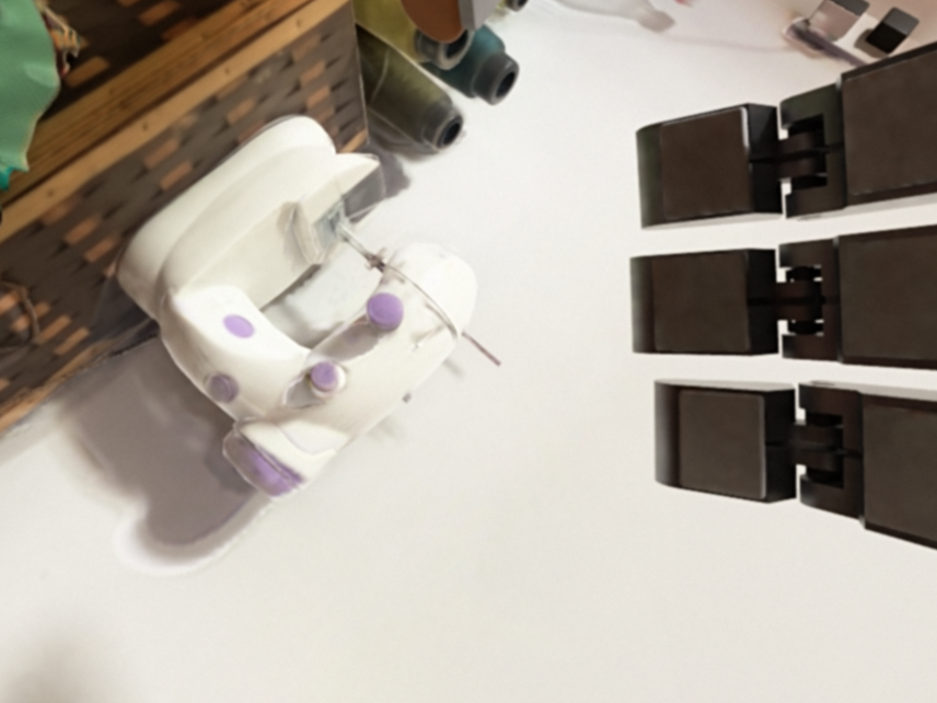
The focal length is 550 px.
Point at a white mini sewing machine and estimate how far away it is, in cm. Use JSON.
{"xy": [287, 426], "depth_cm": 33.1}
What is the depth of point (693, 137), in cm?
14.5
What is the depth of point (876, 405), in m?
0.123
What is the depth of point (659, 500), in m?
0.432
